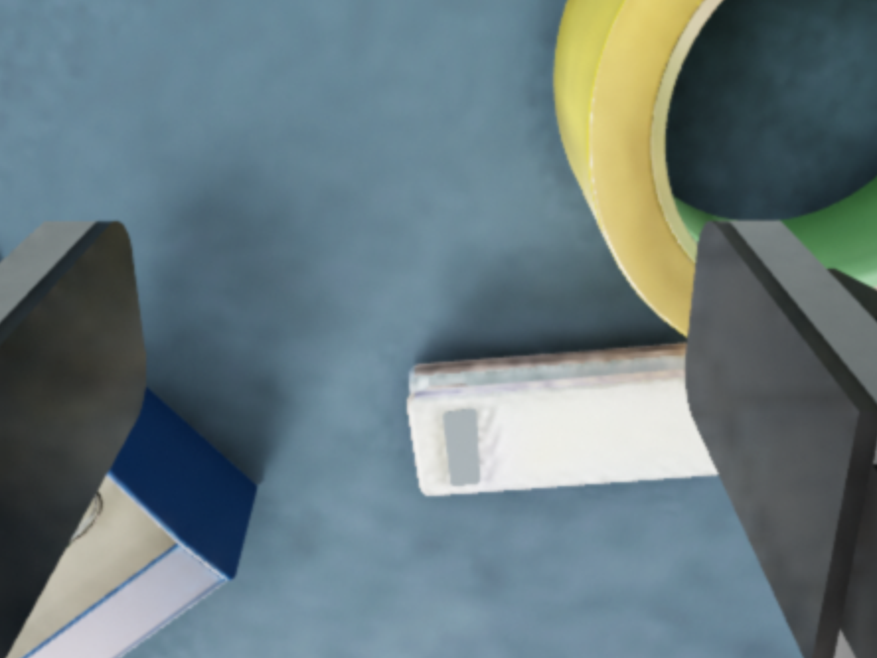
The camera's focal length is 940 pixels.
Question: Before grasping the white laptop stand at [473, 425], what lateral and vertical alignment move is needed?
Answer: Approximately 0.011 metres to the right and 0.090 metres down.

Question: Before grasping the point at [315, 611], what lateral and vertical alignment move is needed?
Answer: Approximately 0.034 metres to the left and 0.166 metres down.

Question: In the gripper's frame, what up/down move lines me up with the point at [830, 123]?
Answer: The TCP, moving up or down in the end effector's frame to center on the point at [830, 123], needs to go 0.017 metres down.

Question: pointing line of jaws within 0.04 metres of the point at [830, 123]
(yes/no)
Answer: no

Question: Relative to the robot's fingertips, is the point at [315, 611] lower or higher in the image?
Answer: The point at [315, 611] is lower in the image.

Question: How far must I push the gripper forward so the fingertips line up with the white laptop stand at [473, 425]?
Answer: Approximately 0.115 metres.

